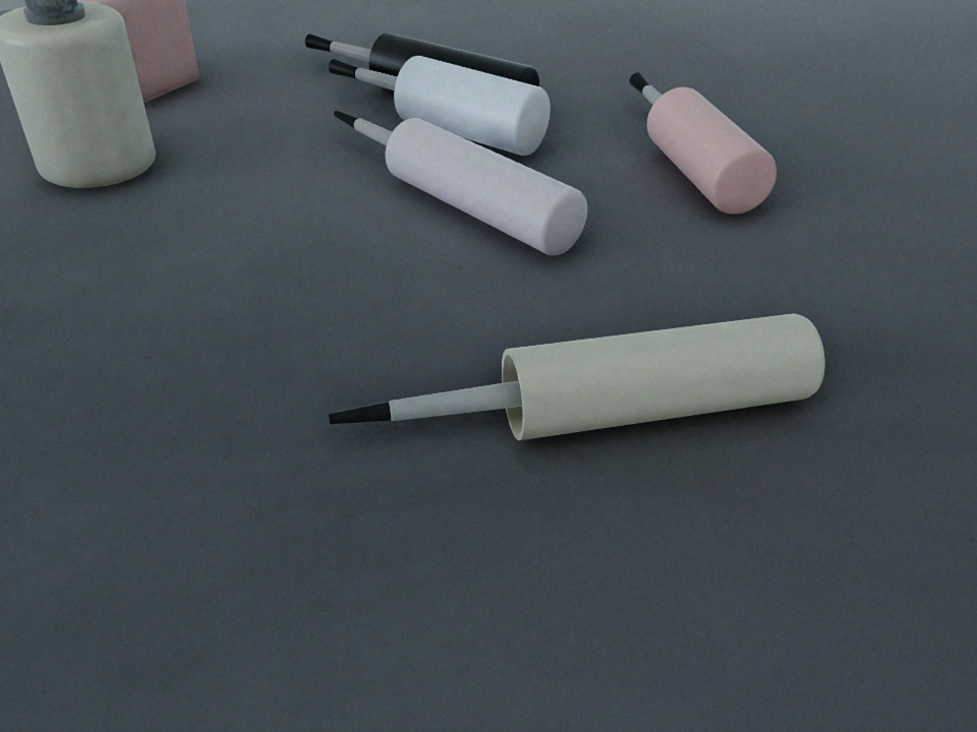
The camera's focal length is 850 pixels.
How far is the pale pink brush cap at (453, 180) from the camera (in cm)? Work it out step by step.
Real size ≈ 1.6 cm
Edges: (443, 201), (472, 142)
Size in pixels = √((472 - 443)² + (201 - 142)²) = 66 px
Depth = focal length × real size / size in pixels = 850 × 1.6 / 66 = 20.6 cm
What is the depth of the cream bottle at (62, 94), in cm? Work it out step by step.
Real size ≈ 2.9 cm
Edges: (17, 109), (135, 70)
Size in pixels = √((135 - 17)² + (109 - 70)²) = 124 px
Depth = focal length × real size / size in pixels = 850 × 2.9 / 124 = 19.9 cm
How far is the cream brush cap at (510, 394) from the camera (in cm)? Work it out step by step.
Real size ≈ 8.5 cm
Edges: (328, 421), (823, 350)
Size in pixels = √((823 - 328)² + (421 - 350)²) = 500 px
Depth = focal length × real size / size in pixels = 850 × 8.5 / 500 = 14.4 cm
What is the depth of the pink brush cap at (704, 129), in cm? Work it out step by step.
Real size ≈ 1.7 cm
Edges: (672, 162), (722, 112)
Size in pixels = √((722 - 672)² + (162 - 112)²) = 71 px
Depth = focal length × real size / size in pixels = 850 × 1.7 / 71 = 20.4 cm
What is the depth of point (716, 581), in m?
0.126
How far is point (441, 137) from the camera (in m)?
0.208
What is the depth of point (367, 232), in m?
0.203
